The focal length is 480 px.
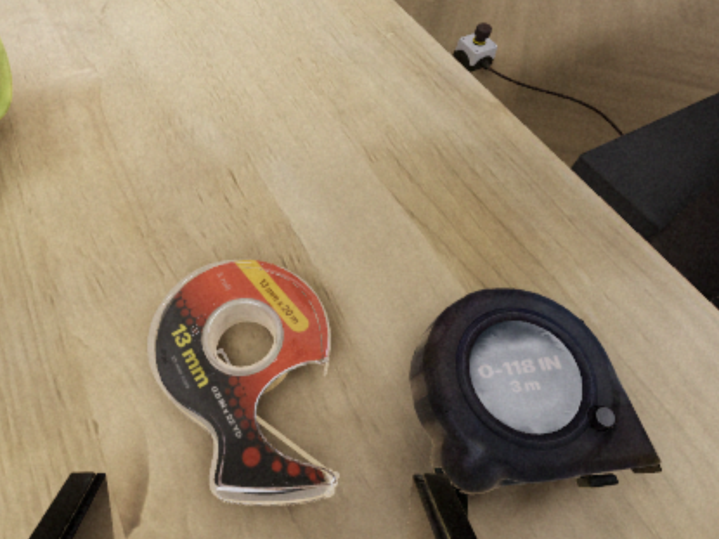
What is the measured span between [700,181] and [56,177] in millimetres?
705

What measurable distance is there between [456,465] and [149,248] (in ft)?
0.476

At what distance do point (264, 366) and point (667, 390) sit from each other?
0.495 feet

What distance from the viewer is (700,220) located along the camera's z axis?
493 mm

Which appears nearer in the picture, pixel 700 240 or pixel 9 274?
pixel 9 274

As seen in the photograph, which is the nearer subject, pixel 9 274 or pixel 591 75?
pixel 9 274

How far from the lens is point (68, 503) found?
81mm

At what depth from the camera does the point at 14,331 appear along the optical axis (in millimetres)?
172

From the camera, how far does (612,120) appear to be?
1.274 meters

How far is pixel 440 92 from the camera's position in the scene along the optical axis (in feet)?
0.871

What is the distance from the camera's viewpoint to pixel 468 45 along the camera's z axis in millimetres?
1272

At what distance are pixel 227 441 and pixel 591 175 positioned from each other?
618 mm

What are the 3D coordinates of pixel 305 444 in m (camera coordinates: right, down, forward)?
(-0.020, 0.061, 0.170)

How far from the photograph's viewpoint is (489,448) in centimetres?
14.7

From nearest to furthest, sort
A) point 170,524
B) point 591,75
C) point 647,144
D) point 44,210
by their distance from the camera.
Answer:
point 170,524 < point 44,210 < point 647,144 < point 591,75

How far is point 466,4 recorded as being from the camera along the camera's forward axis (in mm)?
1458

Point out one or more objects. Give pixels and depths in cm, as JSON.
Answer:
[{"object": "tape dispenser", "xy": [290, 312], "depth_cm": 17.6}, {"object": "black tape measure", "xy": [513, 392], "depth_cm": 15.5}]

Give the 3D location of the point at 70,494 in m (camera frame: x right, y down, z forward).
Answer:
(-0.054, 0.042, 0.083)
